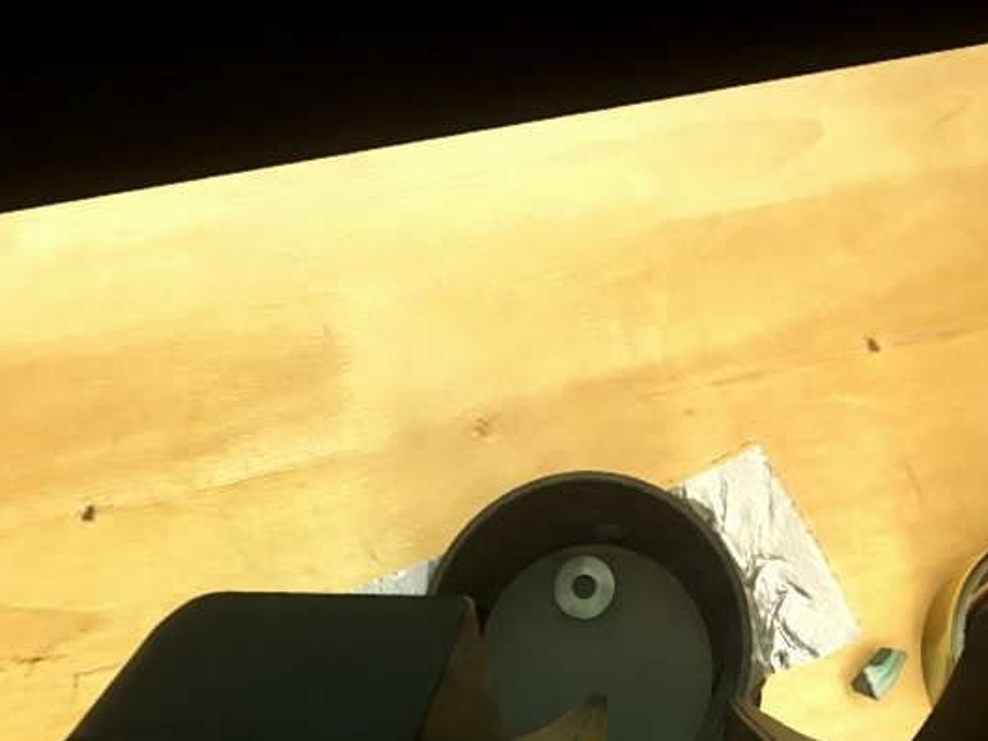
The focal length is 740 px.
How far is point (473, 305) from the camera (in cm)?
29.9
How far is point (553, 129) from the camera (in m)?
0.346
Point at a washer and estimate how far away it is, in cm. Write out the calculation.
Position in the image: (563, 585)
Endpoints: (561, 610), (606, 564)
Size in the image = √((606 − 561)² + (610 − 564)²) = 64 px
True size ≈ 2.0 cm
Distance = focal length × true size / size in the image = 740 × 2.0 / 64 = 23.1 cm
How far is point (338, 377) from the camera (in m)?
0.283
